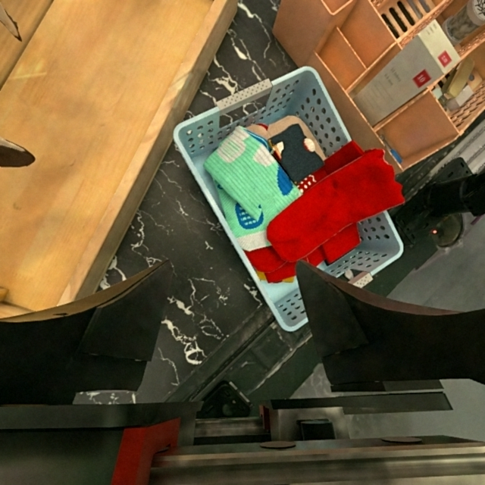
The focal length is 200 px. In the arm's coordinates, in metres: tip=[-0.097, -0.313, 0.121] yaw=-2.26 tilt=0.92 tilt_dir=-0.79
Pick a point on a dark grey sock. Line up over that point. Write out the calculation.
Dark grey sock: at (291, 148)
Where the gripper would land: (219, 250)
Error right in the picture: about 0.098 m
Error up in the picture: about 0.143 m
Picture right, in the arm's axes = (cos(yaw), sin(yaw)) = (cos(-2.26), sin(-2.26)) = (-0.636, -0.772)
Picture up, in the arm's axes = (-sin(yaw), cos(yaw)) = (0.772, -0.636)
Move = error right * picture right + error up * picture up = 0.098 * (-0.636, -0.772) + 0.143 * (0.772, -0.636) = (0.048, -0.167) m
New position = tip + move = (-0.097, -0.313) + (0.048, -0.167) = (-0.049, -0.480) m
Distance to move = sqrt(0.048^2 + (-0.167)^2) = 0.174 m
Already lined up (within 0.02 m)? 0.174 >= 0.02, so no
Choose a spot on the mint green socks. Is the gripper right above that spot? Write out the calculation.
Mint green socks: at (255, 192)
Where the gripper would land: (219, 250)
Error right in the picture: about 0.048 m
Error up in the picture: about 0.081 m
Picture right, in the arm's axes = (cos(yaw), sin(yaw)) = (cos(-2.26), sin(-2.26)) = (-0.636, -0.772)
Picture up, in the arm's axes = (-sin(yaw), cos(yaw)) = (0.772, -0.636)
Move = error right * picture right + error up * picture up = 0.048 * (-0.636, -0.772) + 0.081 * (0.772, -0.636) = (0.032, -0.089) m
New position = tip + move = (-0.097, -0.313) + (0.032, -0.089) = (-0.065, -0.402) m
Distance to move = sqrt(0.032^2 + (-0.089)^2) = 0.095 m
Lined up (within 0.02 m)? 0.095 >= 0.02, so no
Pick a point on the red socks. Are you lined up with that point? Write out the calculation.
Red socks: at (378, 188)
Where the gripper would land: (219, 250)
Error right in the picture: about 0.193 m
Error up in the picture: about 0.077 m
Picture right, in the arm's axes = (cos(yaw), sin(yaw)) = (cos(-2.26), sin(-2.26)) = (-0.636, -0.772)
Picture up, in the arm's axes = (-sin(yaw), cos(yaw)) = (0.772, -0.636)
Move = error right * picture right + error up * picture up = 0.193 * (-0.636, -0.772) + 0.077 * (0.772, -0.636) = (-0.063, -0.198) m
New position = tip + move = (-0.097, -0.313) + (-0.063, -0.198) = (-0.160, -0.511) m
Distance to move = sqrt((-0.063)^2 + (-0.198)^2) = 0.208 m
Lined up (within 0.02 m)? 0.208 >= 0.02, so no
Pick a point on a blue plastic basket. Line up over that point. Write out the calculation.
Blue plastic basket: at (304, 82)
Where the gripper would land: (219, 250)
Error right in the picture: about 0.116 m
Error up in the picture: about 0.235 m
Picture right, in the arm's axes = (cos(yaw), sin(yaw)) = (cos(-2.26), sin(-2.26)) = (-0.636, -0.772)
Picture up, in the arm's axes = (-sin(yaw), cos(yaw)) = (0.772, -0.636)
Move = error right * picture right + error up * picture up = 0.116 * (-0.636, -0.772) + 0.235 * (0.772, -0.636) = (0.108, -0.239) m
New position = tip + move = (-0.097, -0.313) + (0.108, -0.239) = (0.011, -0.552) m
Distance to move = sqrt(0.108^2 + (-0.239)^2) = 0.262 m
Already lined up (within 0.02 m)? 0.262 >= 0.02, so no
